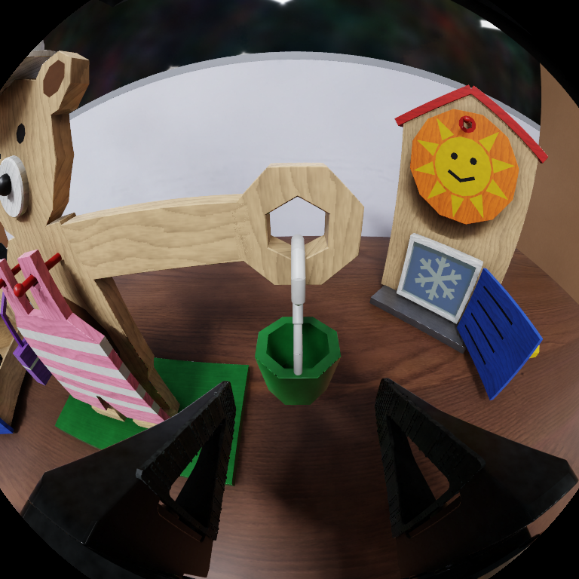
Which object, the sun located at [454, 170] or the bucket located at [296, 354], has more distance to the camera?
[a] the sun [b] the bucket
a
what is distance of the spot at pixel [453, 133] to the camera
[a] 98 millimetres [b] 157 millimetres [c] 254 millimetres
b
Check whether the distance from the camera to the spot at pixel [456, 127] is below 100 millimetres.
[a] Yes [b] No
b
Guess how far the spot at pixel [70, 219] is from the lens.
[a] 154 millimetres [b] 80 millimetres
b
What is the depth value of the swimsuit located at [68, 335]?
[a] 186 millimetres [b] 41 millimetres [c] 87 millimetres [d] 19 millimetres
c
which is deeper the spot at pixel [506, 424] or the spot at pixel [130, 89]
[a] the spot at pixel [506, 424] [b] the spot at pixel [130, 89]
b
Depth difference? the spot at pixel [450, 320] vs. the spot at pixel [200, 402].
[a] 120 millimetres [b] 186 millimetres [c] 78 millimetres
b
What is the direct line distance between the spot at pixel [200, 402] and the sun located at [454, 170]?
[a] 457 millimetres [b] 1379 millimetres [c] 794 millimetres [d] 263 millimetres
d
